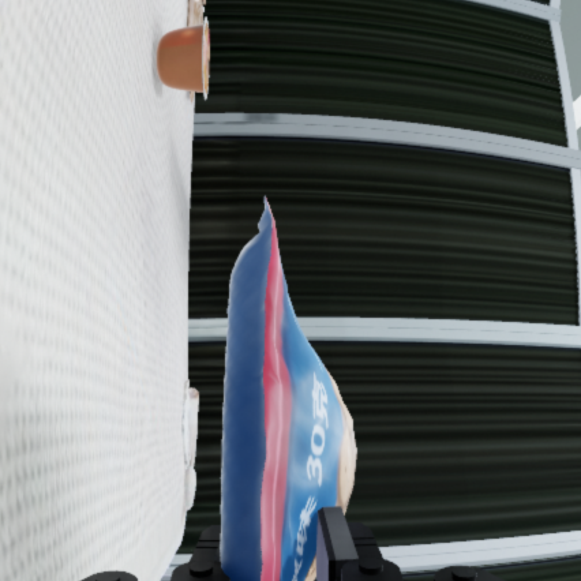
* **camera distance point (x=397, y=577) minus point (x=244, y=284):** -4.6 cm
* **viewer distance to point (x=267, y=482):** 10.3 cm
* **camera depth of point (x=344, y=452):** 15.6 cm
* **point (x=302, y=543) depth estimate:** 13.0 cm
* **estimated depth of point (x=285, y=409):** 12.0 cm
